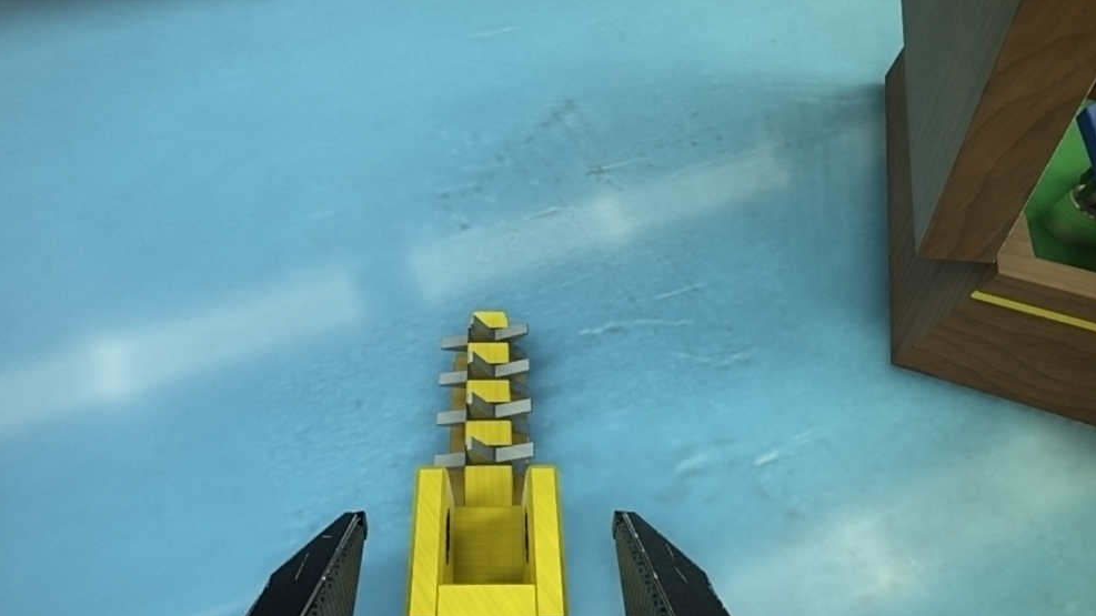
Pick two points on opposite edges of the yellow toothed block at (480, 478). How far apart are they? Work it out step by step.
Actual size ≈ 2.2 cm
Opposite edges: (415, 478), (558, 478)
Size in pixels = 558 − 415 = 143 px
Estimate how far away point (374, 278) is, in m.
0.178
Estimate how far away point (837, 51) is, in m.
0.255
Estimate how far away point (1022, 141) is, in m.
0.102
